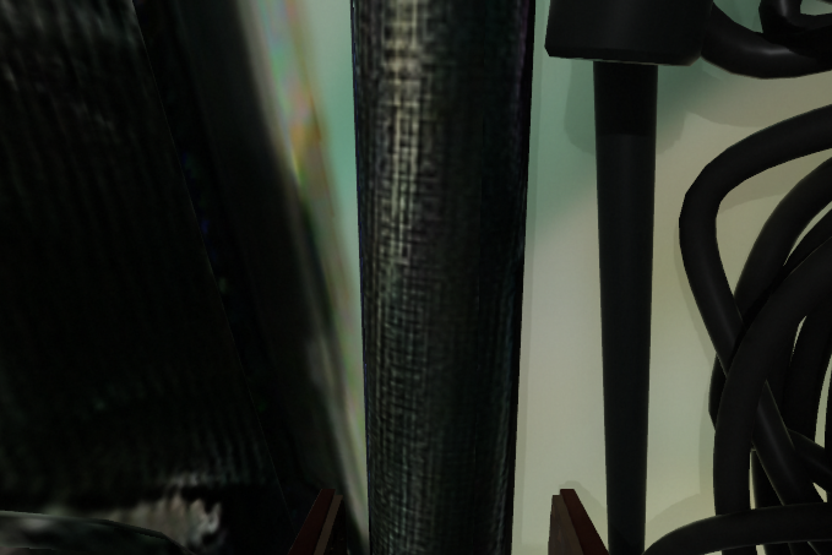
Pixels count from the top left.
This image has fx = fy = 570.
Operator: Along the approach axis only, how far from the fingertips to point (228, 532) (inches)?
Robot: 0.4
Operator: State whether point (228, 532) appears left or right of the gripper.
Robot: left
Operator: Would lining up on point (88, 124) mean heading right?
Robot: No.
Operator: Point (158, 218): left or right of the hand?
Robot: left
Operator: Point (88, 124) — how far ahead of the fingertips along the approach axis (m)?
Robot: 0.007
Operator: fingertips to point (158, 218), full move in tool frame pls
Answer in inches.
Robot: left 2.7; up 2.9; forward 0.7
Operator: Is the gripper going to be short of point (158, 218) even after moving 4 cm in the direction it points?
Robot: No.
